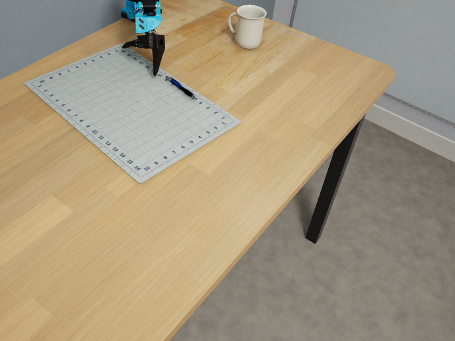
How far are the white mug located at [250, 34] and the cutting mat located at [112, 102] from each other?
1.5ft

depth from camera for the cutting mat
3.8ft

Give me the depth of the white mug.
4.3ft

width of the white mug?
0.3ft

